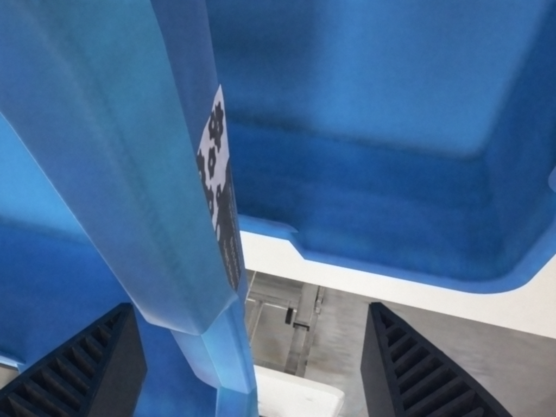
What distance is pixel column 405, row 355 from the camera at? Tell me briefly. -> Approximately 4.2 inches.
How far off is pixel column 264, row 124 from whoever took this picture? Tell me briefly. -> 11.6 inches.
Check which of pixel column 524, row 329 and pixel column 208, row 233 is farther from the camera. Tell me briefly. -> Pixel column 524, row 329 sits farther back.
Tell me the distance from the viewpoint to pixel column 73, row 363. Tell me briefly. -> 4.3 inches, roughly.
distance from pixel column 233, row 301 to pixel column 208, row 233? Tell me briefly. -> They're about 1.3 inches apart.
